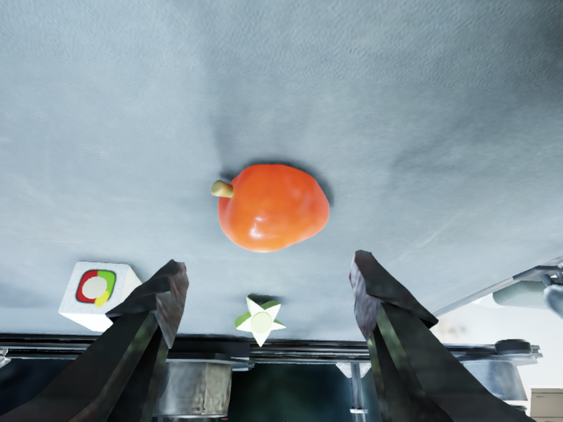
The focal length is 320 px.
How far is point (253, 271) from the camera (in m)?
0.250
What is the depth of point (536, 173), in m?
0.140
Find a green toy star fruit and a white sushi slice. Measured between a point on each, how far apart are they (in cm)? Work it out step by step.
Green toy star fruit: pixel (258, 320), depth ≈ 29.7 cm
White sushi slice: pixel (91, 291), depth ≈ 22.4 cm
Difference in the image plane ≈ 12.1 cm
Depth difference = 29.7 − 22.4 = 7.3 cm
Straight-line distance = √(difference in the image plane² + depth difference²) = √(12.1² + 7.3²) = 14.1 cm
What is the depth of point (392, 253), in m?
0.218
